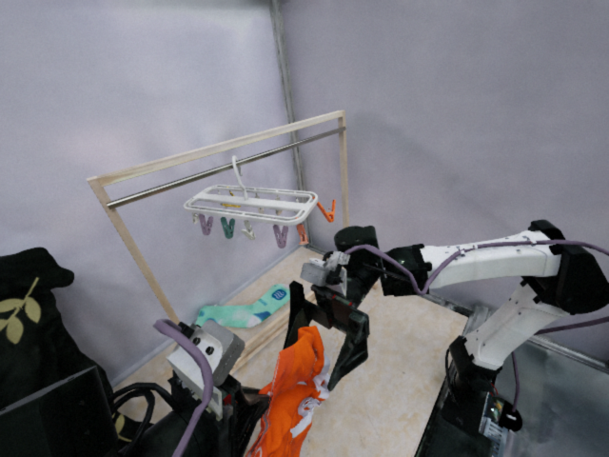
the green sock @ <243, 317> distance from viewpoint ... 34.6 inches
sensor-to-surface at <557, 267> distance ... 14.5 inches
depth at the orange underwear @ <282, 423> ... 14.7 inches
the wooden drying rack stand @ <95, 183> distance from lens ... 15.2 inches
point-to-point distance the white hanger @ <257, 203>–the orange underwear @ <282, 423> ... 15.7 inches
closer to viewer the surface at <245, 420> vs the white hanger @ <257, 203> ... the surface at <245, 420>
